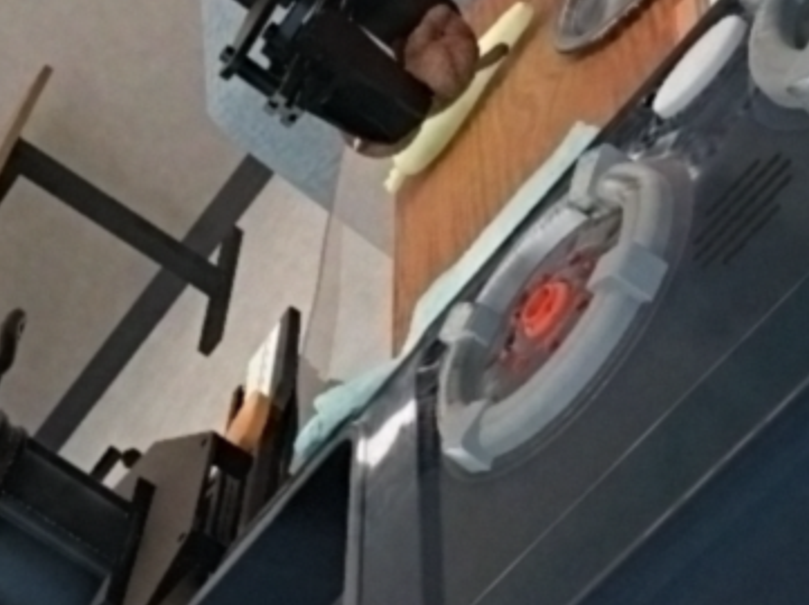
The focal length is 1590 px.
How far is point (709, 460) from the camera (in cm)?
28.5
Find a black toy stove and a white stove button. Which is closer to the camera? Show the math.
Black toy stove: pixel (662, 391), depth ≈ 31.9 cm
White stove button: pixel (722, 41), depth ≈ 38.0 cm
Depths: 31.9 < 38.0
Closer: black toy stove
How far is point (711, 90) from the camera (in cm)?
38.0
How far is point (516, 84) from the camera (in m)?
0.665
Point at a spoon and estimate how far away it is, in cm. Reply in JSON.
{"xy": [503, 30], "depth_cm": 68.2}
